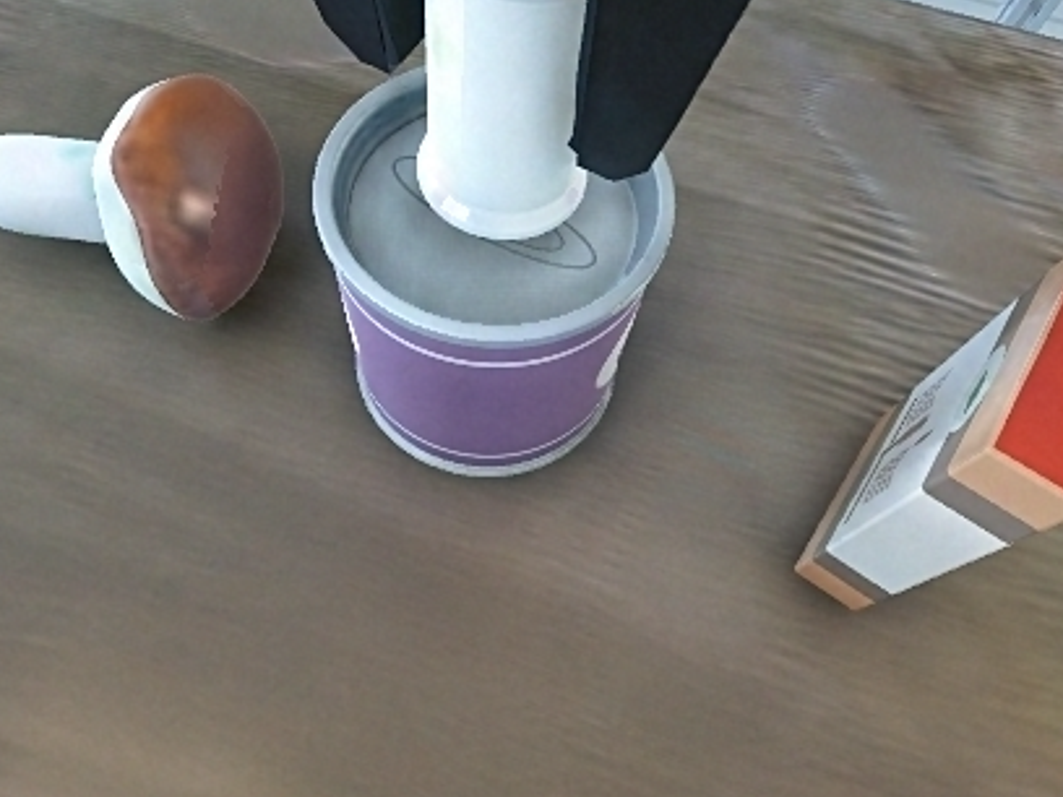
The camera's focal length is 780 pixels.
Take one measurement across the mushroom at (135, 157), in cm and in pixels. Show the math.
True size: about 4.4 cm
Edges: (93, 241), (175, 78)
Apparent size = sqrt((175 - 93)^2 + (241 - 78)^2) = 182 px
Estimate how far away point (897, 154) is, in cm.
22.9
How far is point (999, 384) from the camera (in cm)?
12.0
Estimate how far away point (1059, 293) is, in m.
0.122
